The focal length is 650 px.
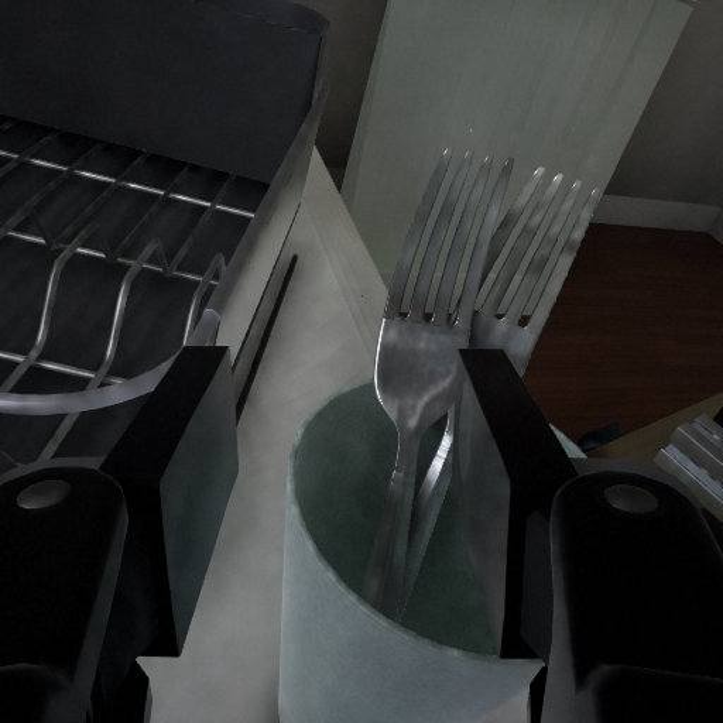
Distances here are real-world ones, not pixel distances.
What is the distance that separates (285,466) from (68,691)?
11.49 inches

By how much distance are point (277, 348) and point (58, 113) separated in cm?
21.9

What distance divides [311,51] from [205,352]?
0.342 meters

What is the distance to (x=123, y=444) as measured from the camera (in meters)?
0.066

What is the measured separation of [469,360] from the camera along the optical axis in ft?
0.293

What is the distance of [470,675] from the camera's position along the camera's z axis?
0.441 feet

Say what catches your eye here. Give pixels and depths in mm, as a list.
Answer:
- dish rack (256, 257): 260 mm
- fork (487, 325): 193 mm

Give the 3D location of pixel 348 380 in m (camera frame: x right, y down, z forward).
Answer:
(-0.008, 0.011, 0.386)

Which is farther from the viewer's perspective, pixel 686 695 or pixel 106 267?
pixel 106 267

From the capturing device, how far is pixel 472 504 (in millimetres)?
82

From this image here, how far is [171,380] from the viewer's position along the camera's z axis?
0.082 metres

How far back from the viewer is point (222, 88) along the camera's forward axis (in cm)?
40.3

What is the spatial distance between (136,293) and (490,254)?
9.81 inches

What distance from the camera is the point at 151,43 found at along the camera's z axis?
0.389m

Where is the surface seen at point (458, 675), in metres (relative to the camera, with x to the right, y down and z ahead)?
(0.020, 0.065, 0.135)

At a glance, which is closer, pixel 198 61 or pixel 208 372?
pixel 208 372

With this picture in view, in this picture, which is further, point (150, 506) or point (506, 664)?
point (506, 664)

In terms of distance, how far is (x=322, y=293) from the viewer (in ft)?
1.481
